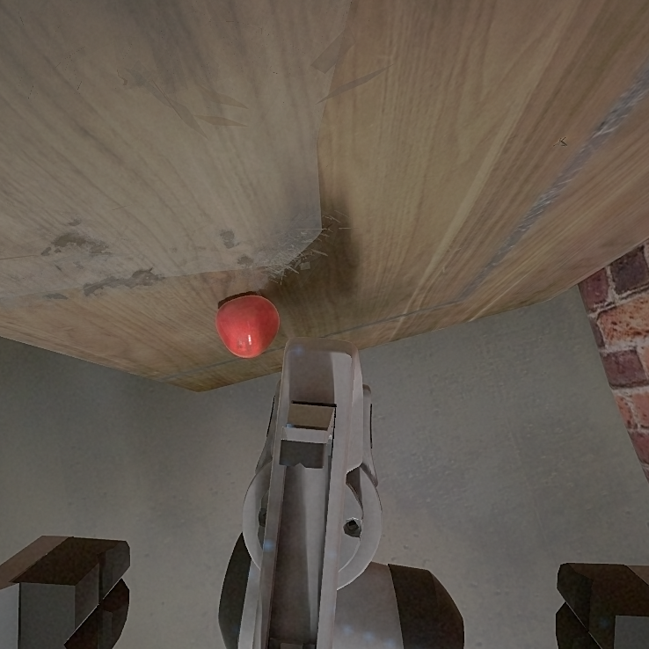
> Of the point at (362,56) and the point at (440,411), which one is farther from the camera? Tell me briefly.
Farther: the point at (440,411)
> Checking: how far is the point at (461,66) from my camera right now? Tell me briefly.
0.218 m from the camera.
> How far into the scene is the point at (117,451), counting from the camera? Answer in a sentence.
It's 0.919 m away.
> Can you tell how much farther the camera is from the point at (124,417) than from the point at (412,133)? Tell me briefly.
Estimated 0.672 m.
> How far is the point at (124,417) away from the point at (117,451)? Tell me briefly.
Estimated: 0.067 m.
